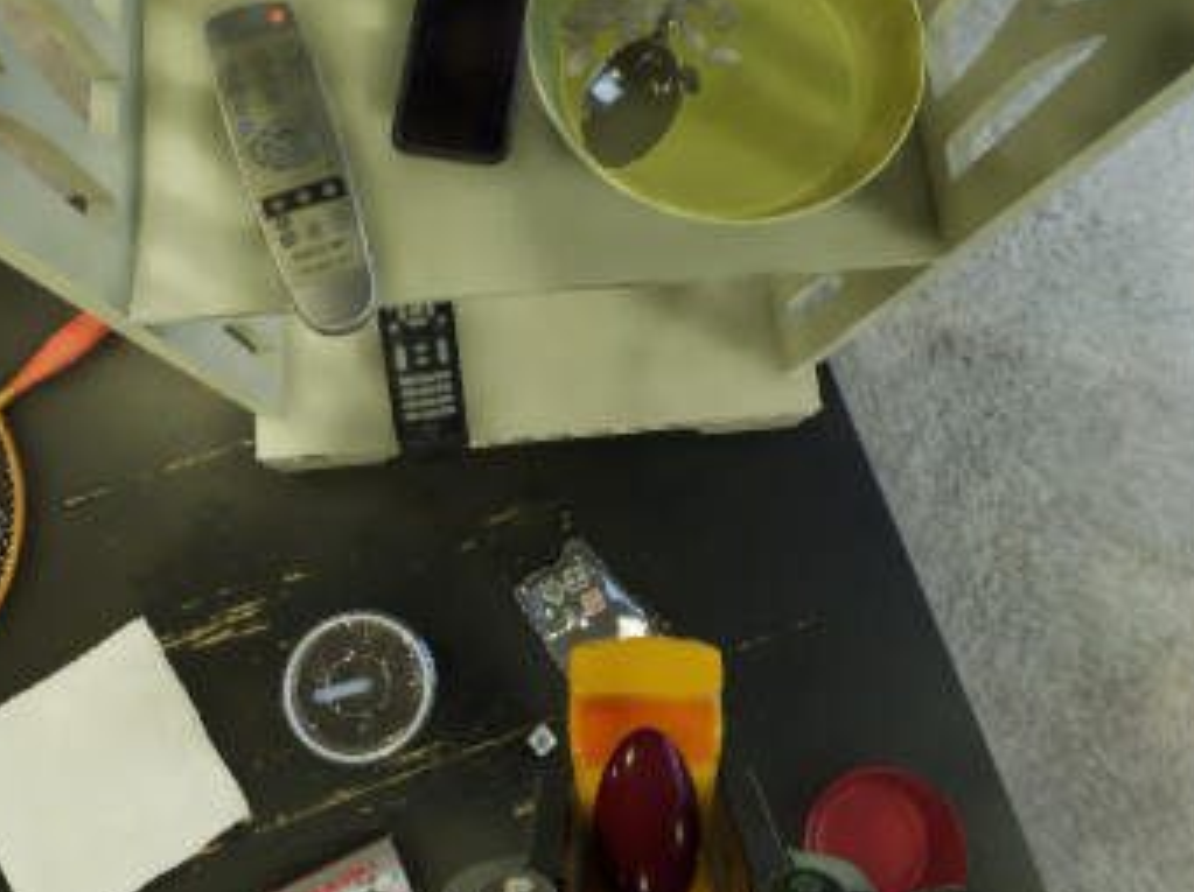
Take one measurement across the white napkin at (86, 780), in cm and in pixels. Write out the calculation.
Actual span ~ 16.7 cm
Edges: (28, 689), (150, 880)
Span in pixels = sqrt((150 - 28)**2 + (880 - 689)**2) = 227 px
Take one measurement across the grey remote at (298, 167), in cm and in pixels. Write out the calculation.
Actual span ~ 4.6 cm
Edges: (245, 186), (346, 152)
Span in pixels = sqrt((346 - 245)**2 + (186 - 152)**2) = 107 px
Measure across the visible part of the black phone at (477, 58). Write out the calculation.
Actual span ~ 5.5 cm
Edges: (406, 47), (525, 66)
Span in pixels = sqrt((525 - 406)**2 + (66 - 47)**2) = 121 px
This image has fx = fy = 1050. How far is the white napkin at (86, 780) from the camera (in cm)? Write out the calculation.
Depth = focal length * actual span / span in pixels = 1050 * 16.7 / 227 = 77.2 cm
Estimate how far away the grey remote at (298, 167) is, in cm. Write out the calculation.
Depth = focal length * actual span / span in pixels = 1050 * 4.6 / 107 = 45.1 cm
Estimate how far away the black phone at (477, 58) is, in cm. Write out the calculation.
Depth = focal length * actual span / span in pixels = 1050 * 5.5 / 121 = 47.7 cm
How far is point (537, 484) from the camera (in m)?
0.85
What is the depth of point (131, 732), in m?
0.79
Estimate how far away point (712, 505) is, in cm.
84.8
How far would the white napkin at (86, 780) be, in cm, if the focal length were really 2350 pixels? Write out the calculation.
Depth = focal length * actual span / span in pixels = 2350 * 16.7 / 227 = 172.9 cm
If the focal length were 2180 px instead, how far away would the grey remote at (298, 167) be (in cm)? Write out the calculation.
Depth = focal length * actual span / span in pixels = 2180 * 4.6 / 107 = 93.7 cm
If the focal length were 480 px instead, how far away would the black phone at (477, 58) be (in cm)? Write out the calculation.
Depth = focal length * actual span / span in pixels = 480 * 5.5 / 121 = 21.8 cm
